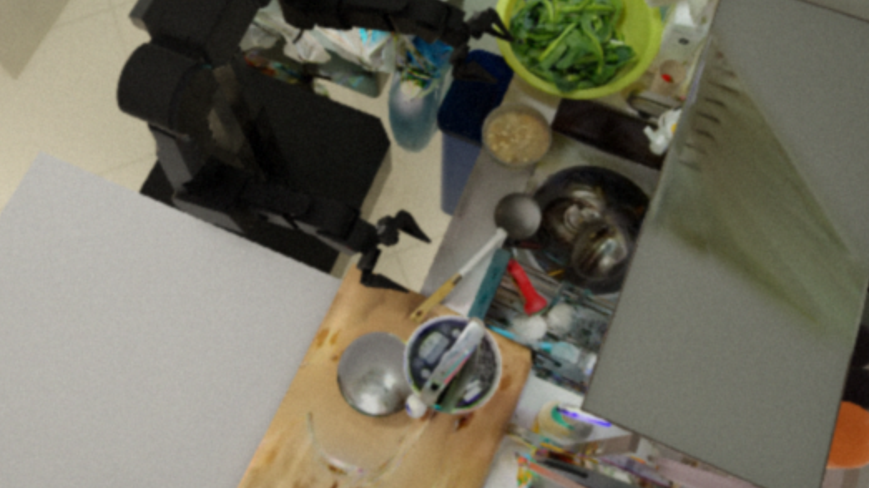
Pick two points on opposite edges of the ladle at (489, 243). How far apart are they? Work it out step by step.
True span ≈ 36.0 cm
Opposite edges: (412, 321), (534, 199)
Apparent span = √((534 − 412)² + (321 − 199)²) = 173 px
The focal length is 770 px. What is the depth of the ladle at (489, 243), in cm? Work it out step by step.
Distance from the camera = focal length × true span ÷ apparent span = 770 × 36.0 ÷ 173 = 160.2 cm
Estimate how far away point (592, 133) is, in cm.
185.6
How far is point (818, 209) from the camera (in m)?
1.09
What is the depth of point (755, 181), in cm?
111.2
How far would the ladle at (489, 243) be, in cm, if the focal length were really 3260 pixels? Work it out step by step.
Distance from the camera = focal length × true span ÷ apparent span = 3260 × 36.0 ÷ 173 = 678.4 cm
